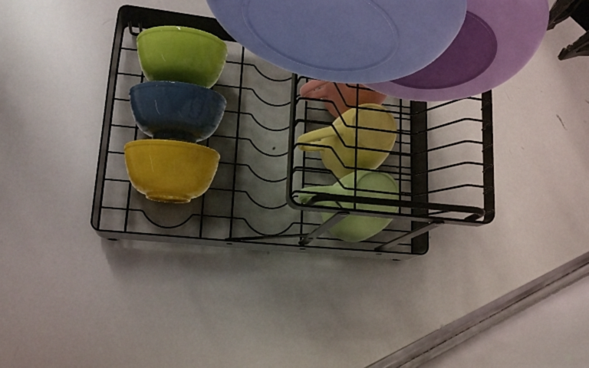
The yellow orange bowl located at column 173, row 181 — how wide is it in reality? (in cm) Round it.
about 10 cm

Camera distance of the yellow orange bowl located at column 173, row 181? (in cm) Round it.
about 68 cm

